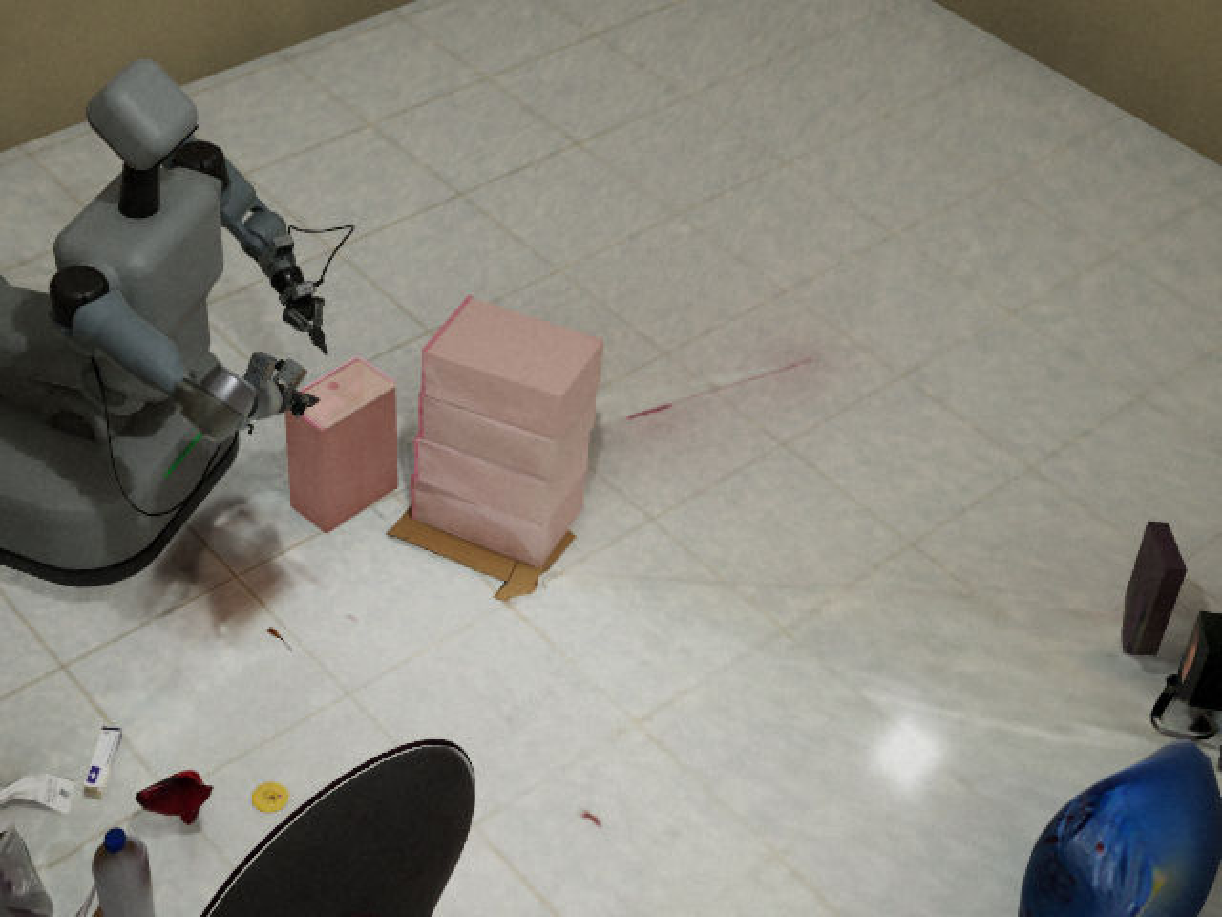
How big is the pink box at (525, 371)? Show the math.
True span ≈ 33.5 cm
Edge pixels: (429, 340), (591, 393)
Apparent span = sqrt((591 - 429)^2 + (393 - 340)^2) = 170 px
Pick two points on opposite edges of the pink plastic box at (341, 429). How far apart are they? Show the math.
True span ≈ 33.4 cm
Edge pixels: (340, 367), (343, 523)
Apparent span = sqrt((343 - 340)^2 + (523 - 367)^2) = 156 px
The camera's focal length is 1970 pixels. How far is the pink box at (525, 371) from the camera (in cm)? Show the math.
Distance = focal length * true span / apparent span = 1970 * 33.5 / 170 = 388.2 cm
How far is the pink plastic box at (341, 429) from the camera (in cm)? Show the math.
Distance = focal length * true span / apparent span = 1970 * 33.4 / 156 = 421.8 cm
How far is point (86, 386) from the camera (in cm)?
374.5
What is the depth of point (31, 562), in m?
3.84
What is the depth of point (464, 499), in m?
4.01
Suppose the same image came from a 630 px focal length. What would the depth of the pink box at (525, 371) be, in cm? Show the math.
Distance = focal length * true span / apparent span = 630 * 33.5 / 170 = 124.1 cm
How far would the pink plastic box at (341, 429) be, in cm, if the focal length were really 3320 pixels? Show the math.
Distance = focal length * true span / apparent span = 3320 * 33.4 / 156 = 710.8 cm
